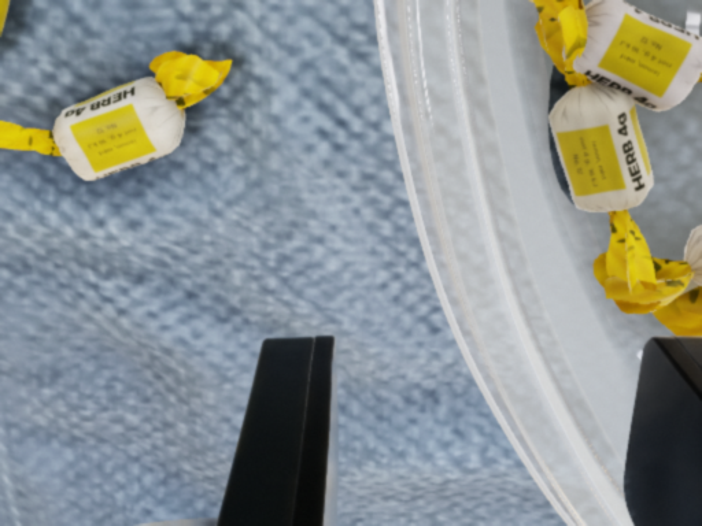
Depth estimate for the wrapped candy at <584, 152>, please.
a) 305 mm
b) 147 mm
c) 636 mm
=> b)
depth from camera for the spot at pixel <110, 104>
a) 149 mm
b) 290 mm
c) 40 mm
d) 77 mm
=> a)
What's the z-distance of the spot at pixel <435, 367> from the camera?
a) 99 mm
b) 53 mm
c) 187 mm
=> c)
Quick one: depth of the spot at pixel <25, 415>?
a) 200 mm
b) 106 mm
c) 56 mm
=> a)
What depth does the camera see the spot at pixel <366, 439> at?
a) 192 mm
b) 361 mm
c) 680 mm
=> a)
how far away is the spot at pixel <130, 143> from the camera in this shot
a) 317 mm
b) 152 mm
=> b)
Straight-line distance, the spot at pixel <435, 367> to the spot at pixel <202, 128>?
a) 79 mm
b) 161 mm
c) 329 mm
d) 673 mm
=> a)
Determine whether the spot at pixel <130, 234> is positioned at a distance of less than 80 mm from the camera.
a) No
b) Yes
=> a)
